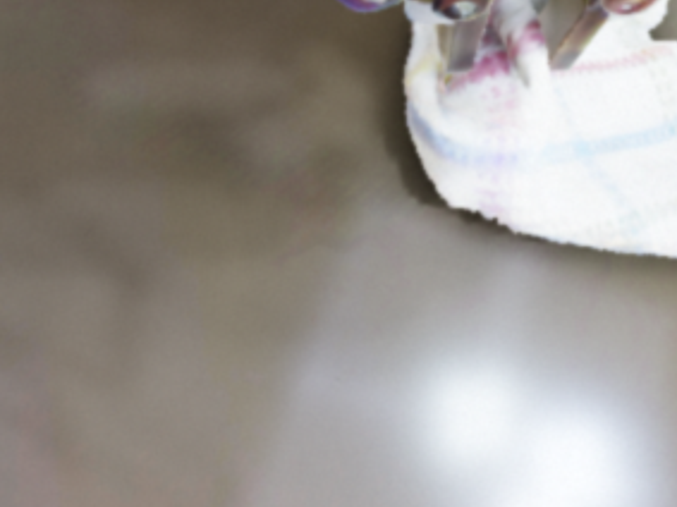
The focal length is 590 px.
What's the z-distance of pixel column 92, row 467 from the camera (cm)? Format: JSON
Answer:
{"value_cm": 17.4}
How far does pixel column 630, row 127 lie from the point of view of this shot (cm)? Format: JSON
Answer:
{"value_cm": 19.0}
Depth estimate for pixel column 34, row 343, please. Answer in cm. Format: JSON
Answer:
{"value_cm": 17.7}
